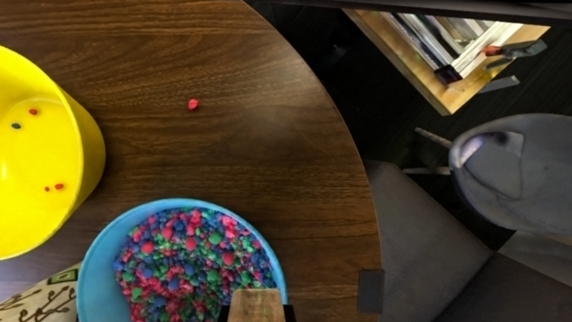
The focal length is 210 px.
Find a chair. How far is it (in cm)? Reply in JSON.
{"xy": [538, 196], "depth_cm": 76.3}
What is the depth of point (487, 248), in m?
0.904
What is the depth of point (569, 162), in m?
0.682
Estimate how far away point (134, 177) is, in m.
0.232
